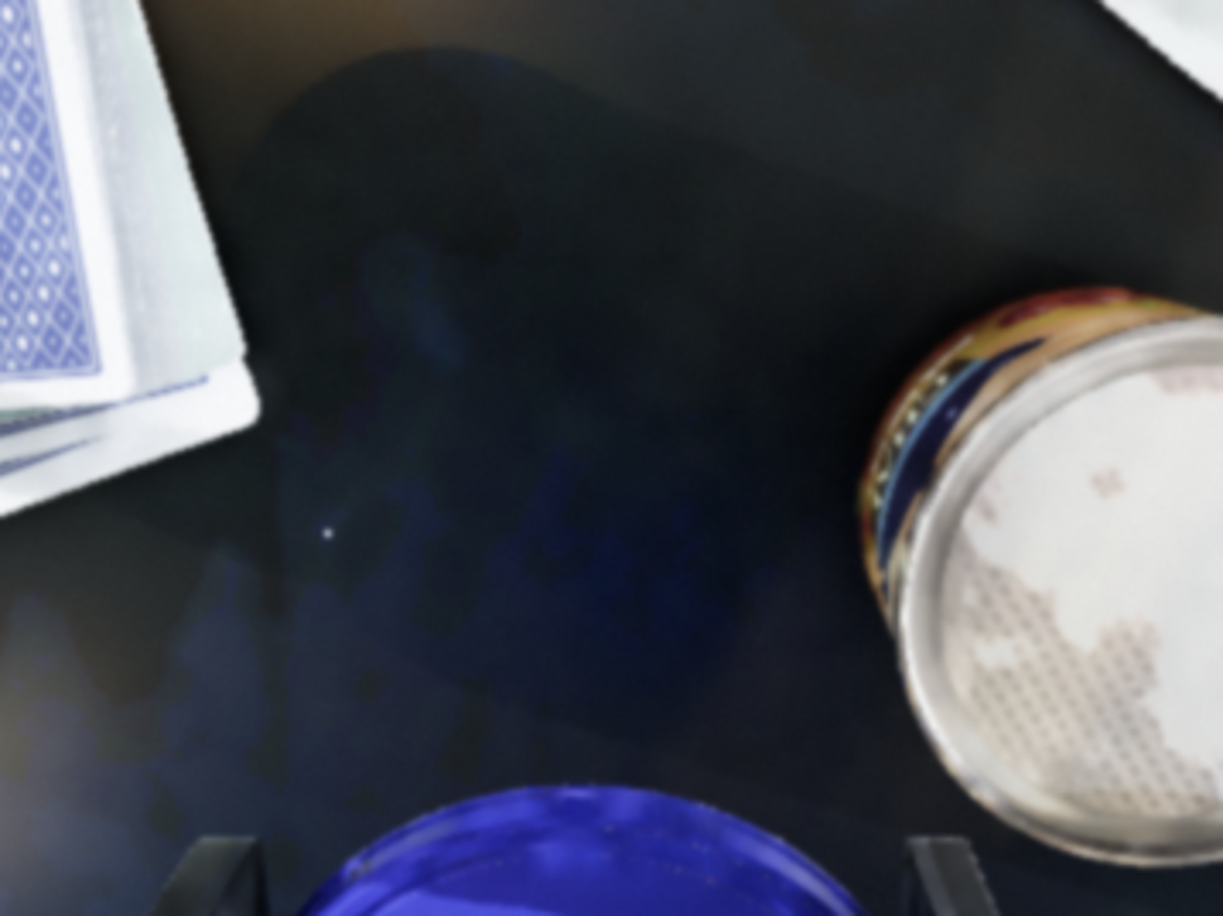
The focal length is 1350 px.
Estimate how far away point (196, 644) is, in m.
0.272
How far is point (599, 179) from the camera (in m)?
0.246
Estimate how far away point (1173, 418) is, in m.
0.196
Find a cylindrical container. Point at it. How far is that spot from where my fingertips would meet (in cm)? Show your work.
Where the fingertips would meet: at (588, 862), depth ≈ 18.0 cm
Cylindrical container: at (913, 521), depth ≈ 19.8 cm
Ahead = object depth - fingertip depth = 19.8 - 18.0 = 1.8 cm
Right of the fingertips ≈ 4.7 cm
Down from the fingertips ≈ -4.6 cm
Total distance = √(ahead² + right² + down²) = √(1.8² + 4.7² + (-4.6)²) = 6.8 cm
